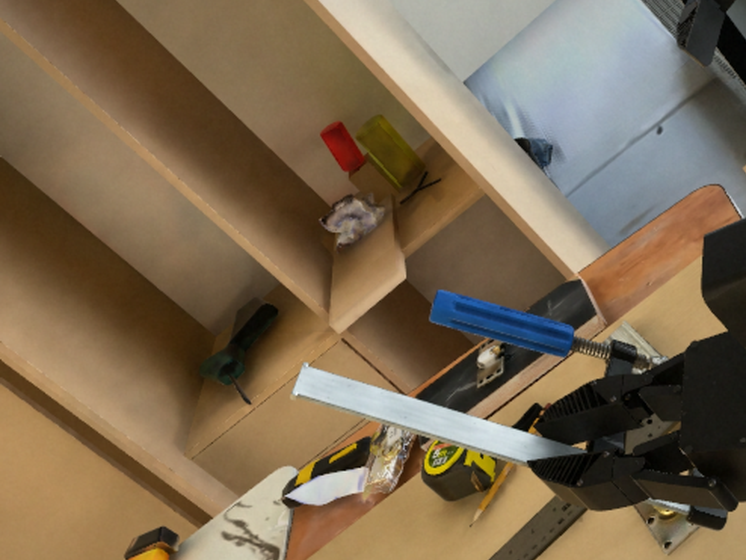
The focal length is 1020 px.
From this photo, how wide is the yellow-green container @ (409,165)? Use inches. 2.9 inches
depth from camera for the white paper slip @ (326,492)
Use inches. 45.9 inches
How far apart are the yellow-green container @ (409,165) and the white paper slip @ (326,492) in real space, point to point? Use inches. 39.4 inches
